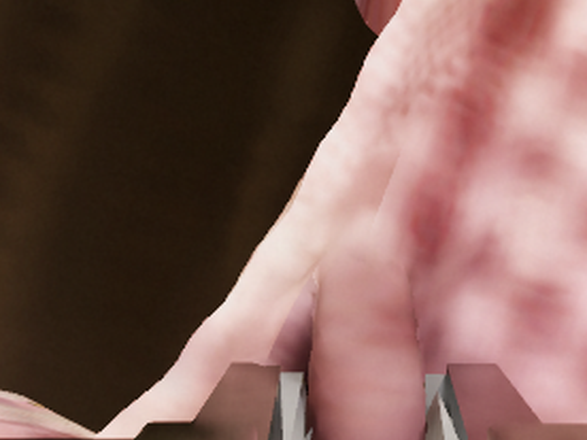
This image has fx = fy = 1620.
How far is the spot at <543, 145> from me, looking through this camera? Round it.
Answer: 15 cm.
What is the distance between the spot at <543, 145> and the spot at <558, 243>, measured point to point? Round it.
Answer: 1 cm.
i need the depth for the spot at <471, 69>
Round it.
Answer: 15 cm.
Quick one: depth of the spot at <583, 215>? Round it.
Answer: 15 cm.
